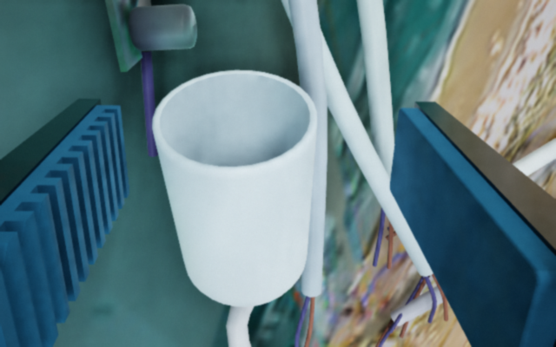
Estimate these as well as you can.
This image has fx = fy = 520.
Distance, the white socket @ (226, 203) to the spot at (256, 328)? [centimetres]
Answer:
7.2 cm.
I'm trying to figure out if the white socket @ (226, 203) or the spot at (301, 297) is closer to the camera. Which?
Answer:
The white socket @ (226, 203).
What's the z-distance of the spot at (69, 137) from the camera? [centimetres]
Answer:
7.1 cm.
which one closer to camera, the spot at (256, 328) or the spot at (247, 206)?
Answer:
The spot at (247, 206).
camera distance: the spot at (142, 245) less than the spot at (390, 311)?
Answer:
Yes.
